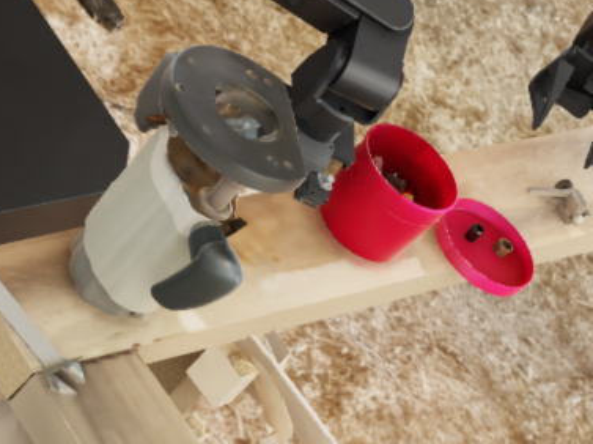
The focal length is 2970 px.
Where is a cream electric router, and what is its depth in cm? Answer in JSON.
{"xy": [158, 259], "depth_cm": 264.5}
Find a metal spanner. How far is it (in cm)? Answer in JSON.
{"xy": [7, 304], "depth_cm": 265.4}
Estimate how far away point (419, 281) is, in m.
3.07
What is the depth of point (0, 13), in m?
3.70
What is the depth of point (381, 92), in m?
2.80
